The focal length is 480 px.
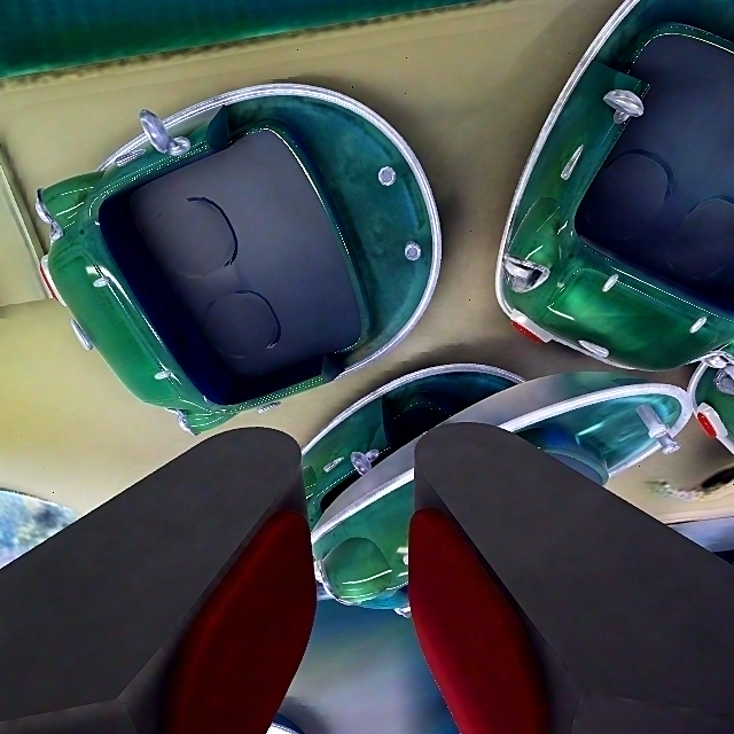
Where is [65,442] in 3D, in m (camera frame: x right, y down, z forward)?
(-0.194, 0.048, 0.310)

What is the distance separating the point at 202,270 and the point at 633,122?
7.84 inches

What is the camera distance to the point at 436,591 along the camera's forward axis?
0.07 metres

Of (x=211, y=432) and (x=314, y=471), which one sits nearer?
(x=314, y=471)

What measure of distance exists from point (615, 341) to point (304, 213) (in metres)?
0.15

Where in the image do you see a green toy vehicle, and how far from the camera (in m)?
(276, 248), 0.223 m

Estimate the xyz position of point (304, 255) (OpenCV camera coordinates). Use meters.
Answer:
(-0.029, -0.052, 0.225)

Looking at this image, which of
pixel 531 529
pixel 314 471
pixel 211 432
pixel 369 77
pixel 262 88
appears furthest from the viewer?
pixel 211 432

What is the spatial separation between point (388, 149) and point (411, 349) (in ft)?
0.37

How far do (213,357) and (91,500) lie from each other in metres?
0.17

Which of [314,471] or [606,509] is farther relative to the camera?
[314,471]

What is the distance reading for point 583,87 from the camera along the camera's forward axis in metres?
0.20

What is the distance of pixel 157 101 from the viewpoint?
224mm

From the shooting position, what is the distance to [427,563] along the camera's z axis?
7.0cm

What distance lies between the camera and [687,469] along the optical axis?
1.063 feet

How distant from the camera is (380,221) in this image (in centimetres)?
22.5

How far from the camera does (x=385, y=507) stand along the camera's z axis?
18.9 cm

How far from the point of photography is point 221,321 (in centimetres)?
24.0
